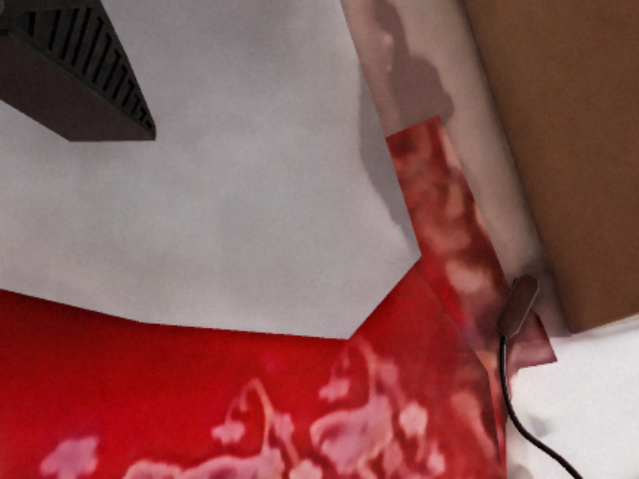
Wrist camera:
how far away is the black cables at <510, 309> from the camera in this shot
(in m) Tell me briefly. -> Estimated at 0.290 m.
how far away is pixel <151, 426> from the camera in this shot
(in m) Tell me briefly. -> Estimated at 0.265 m.
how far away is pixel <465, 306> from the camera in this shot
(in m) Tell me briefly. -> Estimated at 0.298 m.
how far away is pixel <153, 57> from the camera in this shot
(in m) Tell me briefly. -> Estimated at 0.323 m.
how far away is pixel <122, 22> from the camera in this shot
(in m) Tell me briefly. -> Estimated at 0.329 m.
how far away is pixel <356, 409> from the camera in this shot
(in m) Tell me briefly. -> Estimated at 0.274 m.
